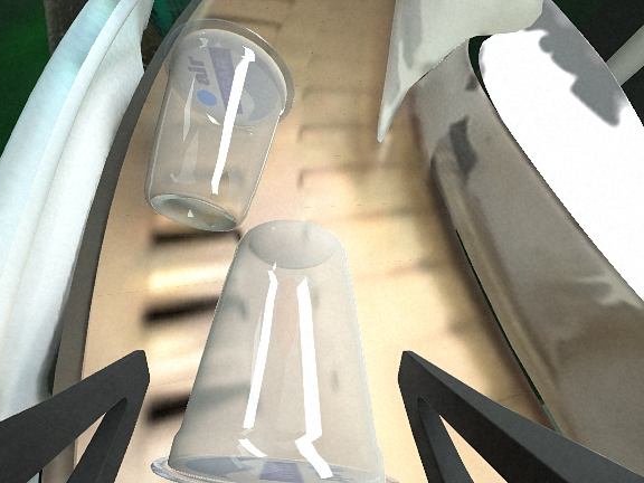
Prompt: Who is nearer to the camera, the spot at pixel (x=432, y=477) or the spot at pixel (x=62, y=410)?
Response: the spot at pixel (x=62, y=410)

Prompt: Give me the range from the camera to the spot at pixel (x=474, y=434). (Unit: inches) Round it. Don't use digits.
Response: three inches

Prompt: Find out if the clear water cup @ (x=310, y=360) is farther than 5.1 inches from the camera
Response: no

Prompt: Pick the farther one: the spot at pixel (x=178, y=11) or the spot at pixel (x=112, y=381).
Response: the spot at pixel (x=178, y=11)

